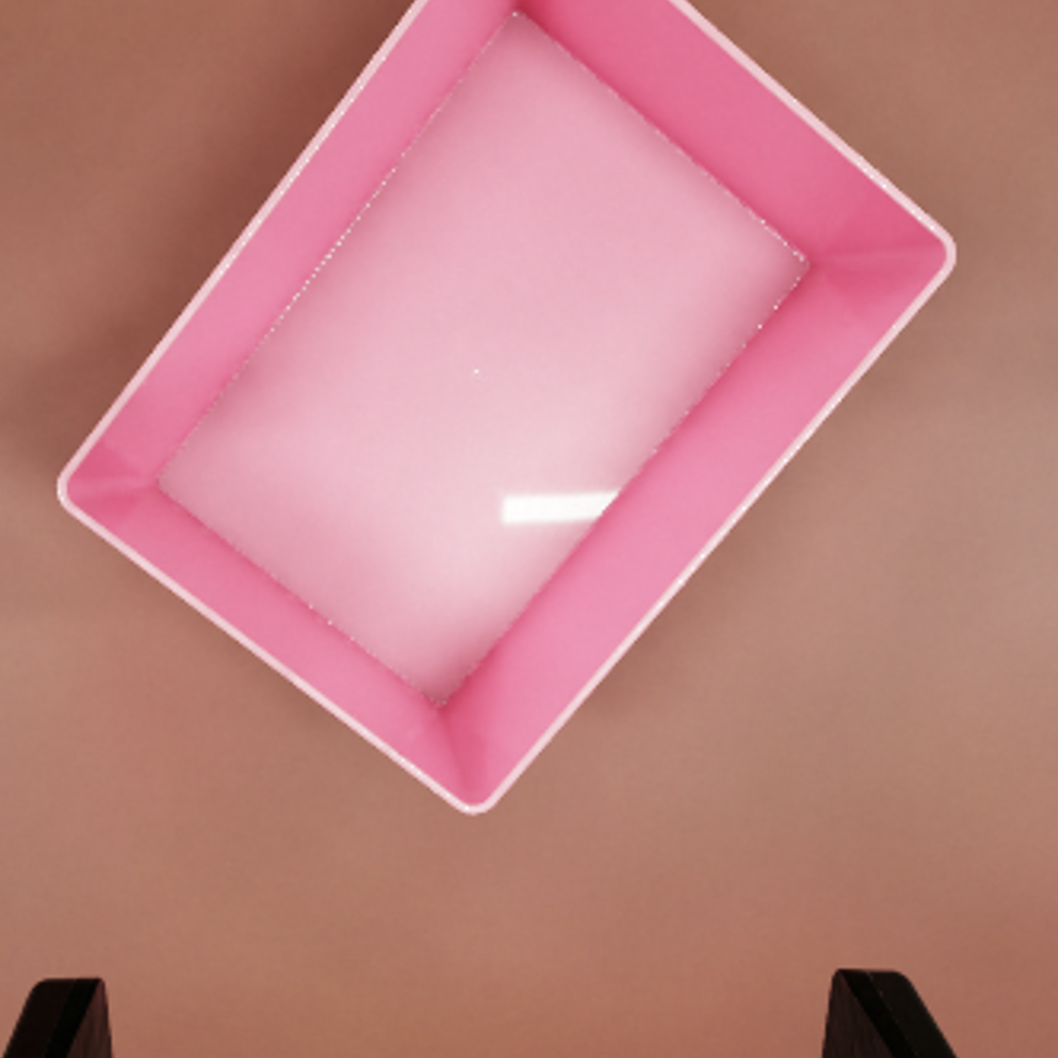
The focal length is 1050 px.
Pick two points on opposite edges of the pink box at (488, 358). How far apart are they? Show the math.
Physical size ≈ 33.4 cm
Opposite edges: (245, 643), (747, 57)
Apparent size = √((747 − 245)² + (643 − 57)²) = 772 px
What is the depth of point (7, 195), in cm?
53.0
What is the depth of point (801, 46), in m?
0.53
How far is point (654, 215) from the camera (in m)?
0.54
